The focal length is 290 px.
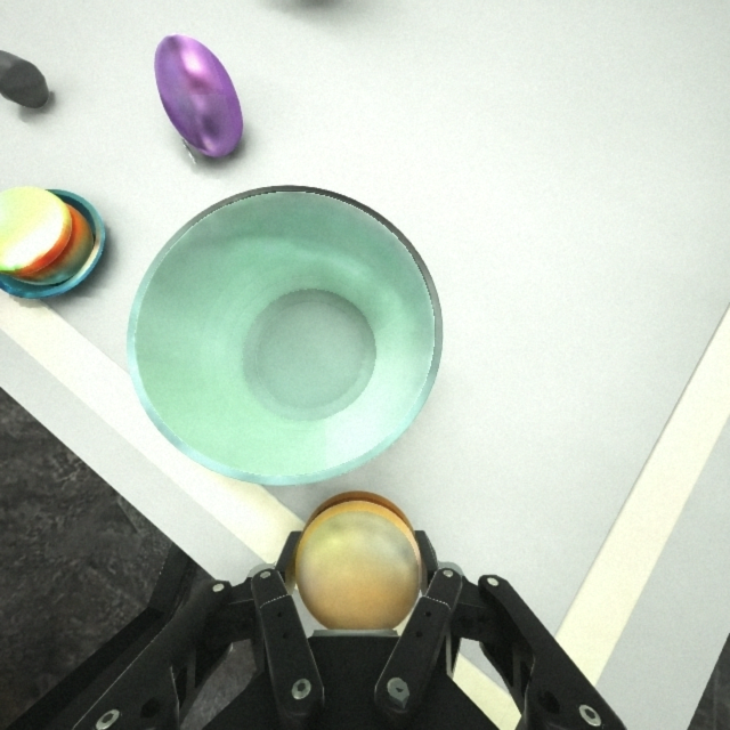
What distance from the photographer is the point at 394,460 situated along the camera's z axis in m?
0.215

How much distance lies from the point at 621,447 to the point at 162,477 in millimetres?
336

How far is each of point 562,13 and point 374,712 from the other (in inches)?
21.27

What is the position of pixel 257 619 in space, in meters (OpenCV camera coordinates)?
(-0.042, 0.100, 0.115)

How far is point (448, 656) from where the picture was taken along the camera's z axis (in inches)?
4.15

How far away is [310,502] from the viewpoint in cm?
21.0

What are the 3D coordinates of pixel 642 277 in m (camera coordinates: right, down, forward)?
(0.228, -0.072, 0.242)

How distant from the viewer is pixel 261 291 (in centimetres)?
22.3

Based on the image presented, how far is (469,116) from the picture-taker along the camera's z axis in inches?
10.83

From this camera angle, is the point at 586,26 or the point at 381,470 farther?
the point at 586,26

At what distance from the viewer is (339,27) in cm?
29.8

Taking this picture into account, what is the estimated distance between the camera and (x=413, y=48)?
0.958 feet

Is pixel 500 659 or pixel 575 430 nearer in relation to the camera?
pixel 500 659

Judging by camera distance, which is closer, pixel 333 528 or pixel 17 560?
pixel 333 528

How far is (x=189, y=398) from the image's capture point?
0.556 ft

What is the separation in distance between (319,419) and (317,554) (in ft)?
0.294

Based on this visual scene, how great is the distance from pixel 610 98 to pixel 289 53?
313 mm
